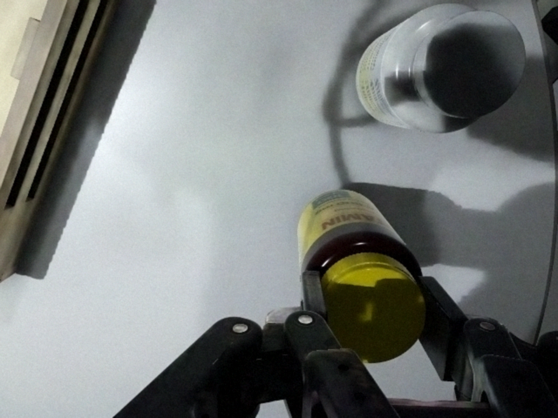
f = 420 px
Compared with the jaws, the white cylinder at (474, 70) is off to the right.
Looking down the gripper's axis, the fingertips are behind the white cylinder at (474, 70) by 2 centimetres.
